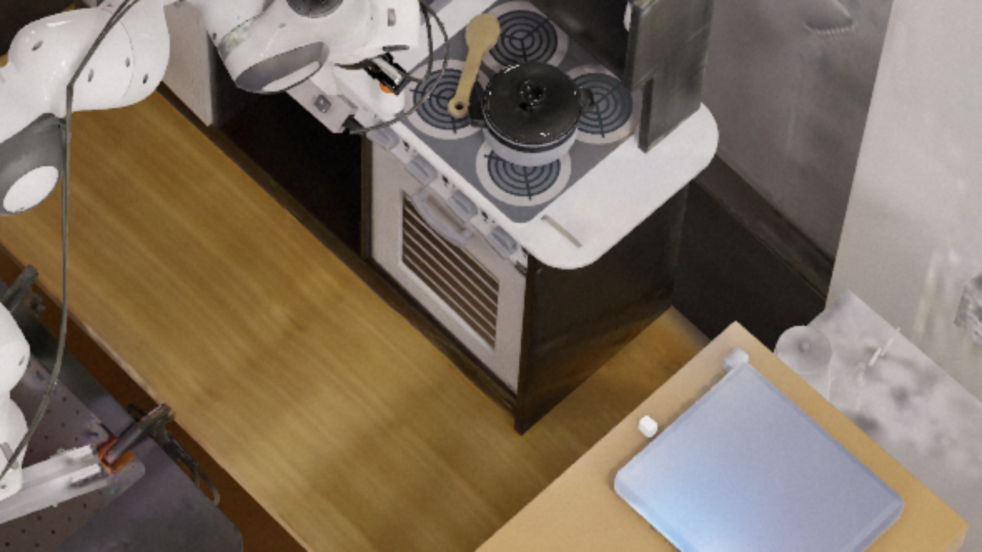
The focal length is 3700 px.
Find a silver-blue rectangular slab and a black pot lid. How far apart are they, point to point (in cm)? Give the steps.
Silver-blue rectangular slab: at (734, 438), depth ≈ 380.0 cm
Black pot lid: at (518, 93), depth ≈ 454.1 cm
Gap across the image ≈ 41.8 cm
Depth gap = 454.1 − 380.0 = 74.1 cm
Total distance = √(gap across the image² + depth gap²) = √(41.8² + 74.1²) = 85.1 cm
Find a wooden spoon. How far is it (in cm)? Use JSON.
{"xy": [478, 37], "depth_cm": 466.2}
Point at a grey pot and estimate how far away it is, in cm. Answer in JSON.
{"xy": [541, 152], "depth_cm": 453.7}
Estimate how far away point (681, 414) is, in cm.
385.8
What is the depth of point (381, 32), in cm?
421.1
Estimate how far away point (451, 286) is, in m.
4.870
